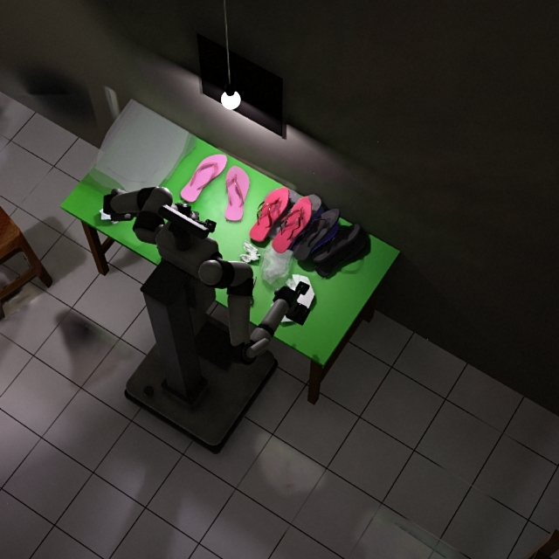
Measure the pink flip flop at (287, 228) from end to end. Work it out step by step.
Actual span ≈ 23.5 cm
Opposite edges: (273, 248), (310, 201)
Span in pixels = √((310 − 273)² + (248 − 201)²) = 60 px
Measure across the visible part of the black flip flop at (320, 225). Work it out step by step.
Actual span ≈ 25.2 cm
Opposite edges: (295, 257), (335, 208)
Span in pixels = √((335 − 295)² + (257 − 208)²) = 63 px
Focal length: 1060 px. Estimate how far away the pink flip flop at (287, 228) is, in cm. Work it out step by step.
Distance = focal length × actual span / span in pixels = 1060 × 23.5 / 60 = 415.2 cm
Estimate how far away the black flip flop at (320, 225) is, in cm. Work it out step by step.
Distance = focal length × actual span / span in pixels = 1060 × 25.2 / 63 = 424.0 cm
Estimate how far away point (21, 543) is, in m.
4.346
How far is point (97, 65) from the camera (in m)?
4.433
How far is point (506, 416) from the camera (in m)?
4.586
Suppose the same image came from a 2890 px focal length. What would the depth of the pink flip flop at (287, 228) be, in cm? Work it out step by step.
Distance = focal length × actual span / span in pixels = 2890 × 23.5 / 60 = 1131.9 cm
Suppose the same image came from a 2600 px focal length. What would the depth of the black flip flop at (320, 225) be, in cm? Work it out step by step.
Distance = focal length × actual span / span in pixels = 2600 × 25.2 / 63 = 1040.0 cm
